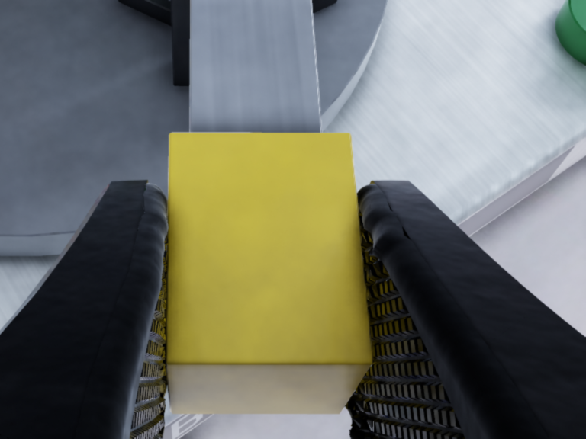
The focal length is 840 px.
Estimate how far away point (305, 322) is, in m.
0.073
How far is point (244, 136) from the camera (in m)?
0.082
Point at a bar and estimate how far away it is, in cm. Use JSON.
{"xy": [301, 315], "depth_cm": 7.4}
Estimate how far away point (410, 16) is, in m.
0.187
